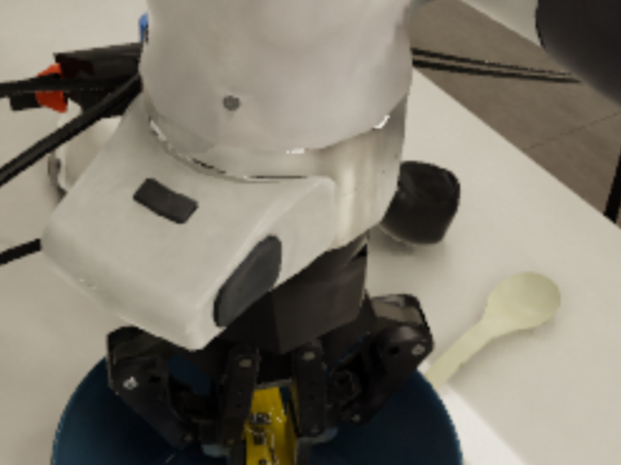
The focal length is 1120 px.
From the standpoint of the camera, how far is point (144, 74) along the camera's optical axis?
355mm

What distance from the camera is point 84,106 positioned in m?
0.442

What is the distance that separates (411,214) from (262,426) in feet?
0.571

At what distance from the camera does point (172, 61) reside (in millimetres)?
333

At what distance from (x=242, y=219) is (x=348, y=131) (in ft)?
0.135

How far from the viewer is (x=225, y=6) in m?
0.302

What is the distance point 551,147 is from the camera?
221.8cm

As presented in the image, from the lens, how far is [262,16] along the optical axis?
0.990 feet

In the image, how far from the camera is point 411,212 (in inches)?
25.59

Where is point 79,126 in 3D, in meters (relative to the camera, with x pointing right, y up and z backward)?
(-0.078, 0.036, -0.370)

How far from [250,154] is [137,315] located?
0.194ft

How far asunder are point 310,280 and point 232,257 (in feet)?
0.210

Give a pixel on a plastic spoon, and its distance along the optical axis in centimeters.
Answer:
[506, 300], 65.3 centimeters

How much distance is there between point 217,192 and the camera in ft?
1.123

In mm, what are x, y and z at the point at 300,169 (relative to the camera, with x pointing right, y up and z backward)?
(-3, 19, -341)
